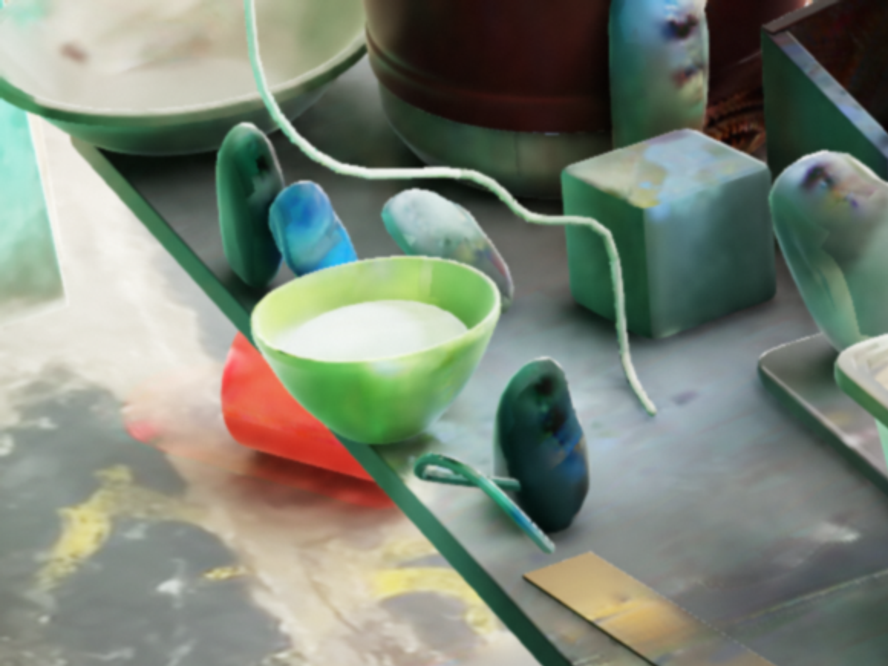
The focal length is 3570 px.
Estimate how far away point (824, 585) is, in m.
1.216
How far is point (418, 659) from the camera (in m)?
2.585
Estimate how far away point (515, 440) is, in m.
1.251
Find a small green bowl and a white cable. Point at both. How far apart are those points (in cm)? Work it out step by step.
Small green bowl: at (381, 388), depth ≈ 128.0 cm
White cable: at (619, 299), depth ≈ 133.6 cm
Gap in the image plane ≈ 9.4 cm
Depth gap = 133.6 - 128.0 = 5.6 cm
Total distance = sqrt(gap in the image plane^2 + depth gap^2) = sqrt(9.4^2 + 5.6^2) = 10.9 cm
